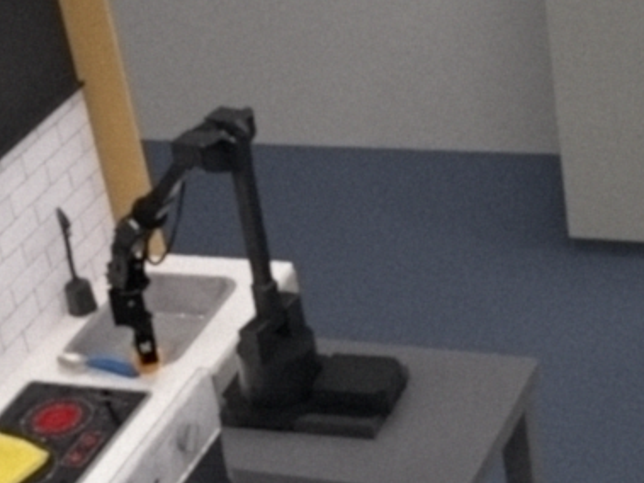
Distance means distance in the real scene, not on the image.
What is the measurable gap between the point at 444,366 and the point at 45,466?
1.735 feet

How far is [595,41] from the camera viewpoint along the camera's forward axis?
3.888 metres

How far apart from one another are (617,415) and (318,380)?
4.762ft

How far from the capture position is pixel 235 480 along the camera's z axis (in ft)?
7.379

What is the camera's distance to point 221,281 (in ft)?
8.849

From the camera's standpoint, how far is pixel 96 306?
267.4 cm

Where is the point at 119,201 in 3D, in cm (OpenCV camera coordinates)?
(-30.6, -6.0, 276.9)

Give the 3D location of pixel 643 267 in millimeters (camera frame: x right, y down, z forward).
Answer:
(721, 59, 4083)

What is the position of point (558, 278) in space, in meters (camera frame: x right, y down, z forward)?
(0.532, 0.082, 4.103)

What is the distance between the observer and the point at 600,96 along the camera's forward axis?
3.948 metres

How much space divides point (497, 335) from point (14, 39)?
1689 mm

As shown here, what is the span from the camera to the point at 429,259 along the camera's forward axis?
427.3cm

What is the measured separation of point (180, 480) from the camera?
2.425 m

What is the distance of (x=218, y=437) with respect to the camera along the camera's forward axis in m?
2.514

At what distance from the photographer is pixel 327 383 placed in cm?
227.5
